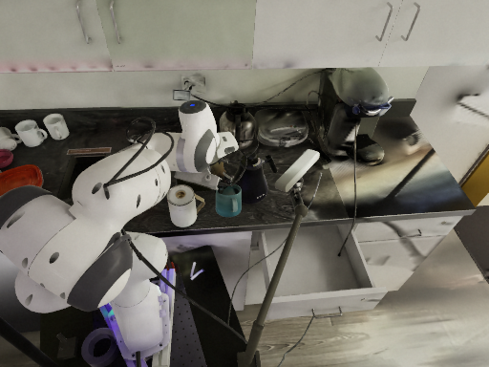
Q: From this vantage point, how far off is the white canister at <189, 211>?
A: It's about 3.7ft away.
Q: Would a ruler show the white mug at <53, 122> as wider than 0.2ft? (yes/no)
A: yes
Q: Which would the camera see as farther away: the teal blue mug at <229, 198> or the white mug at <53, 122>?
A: The white mug, it's more distant.
